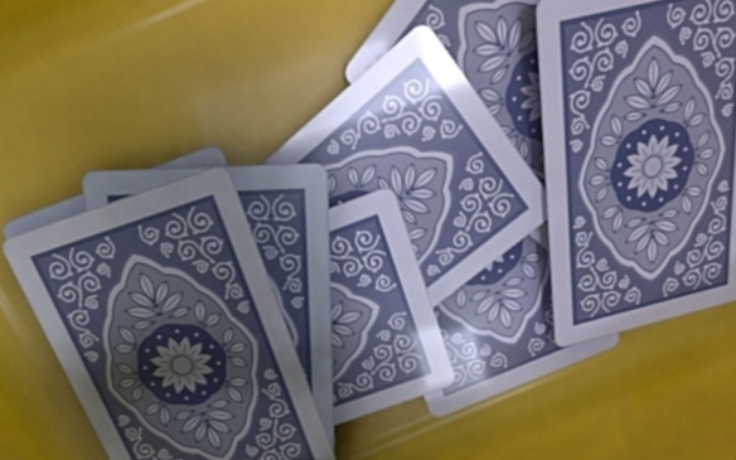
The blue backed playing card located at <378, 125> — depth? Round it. 14 centimetres
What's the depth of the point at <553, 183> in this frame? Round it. 15 centimetres
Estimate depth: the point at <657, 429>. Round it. 15 centimetres
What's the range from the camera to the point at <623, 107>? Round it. 15 centimetres
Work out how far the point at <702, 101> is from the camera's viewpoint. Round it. 15 centimetres
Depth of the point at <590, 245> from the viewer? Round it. 15 centimetres
